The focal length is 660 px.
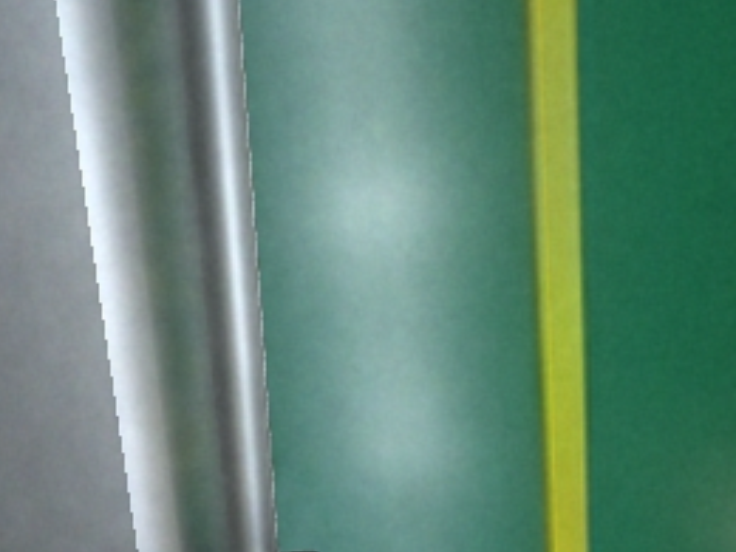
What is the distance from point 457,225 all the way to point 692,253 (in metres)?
0.101

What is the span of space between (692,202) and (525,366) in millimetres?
89

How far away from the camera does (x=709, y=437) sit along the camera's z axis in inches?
12.33

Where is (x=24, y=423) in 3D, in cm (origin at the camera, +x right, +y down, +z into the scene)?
(-6.4, 2.8, 11.1)

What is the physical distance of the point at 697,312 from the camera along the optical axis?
0.985ft

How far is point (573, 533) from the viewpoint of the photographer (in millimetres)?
301

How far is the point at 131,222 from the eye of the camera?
0.114 m

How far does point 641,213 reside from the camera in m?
0.285

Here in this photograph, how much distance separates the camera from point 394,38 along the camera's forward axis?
0.245 m

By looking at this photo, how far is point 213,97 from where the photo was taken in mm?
156

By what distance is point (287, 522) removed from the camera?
25.9cm

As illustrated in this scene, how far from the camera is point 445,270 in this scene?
0.865 feet

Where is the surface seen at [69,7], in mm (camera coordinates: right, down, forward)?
(-48, -41, 106)

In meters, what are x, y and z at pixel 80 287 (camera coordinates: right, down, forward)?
(-0.052, 0.003, 0.111)
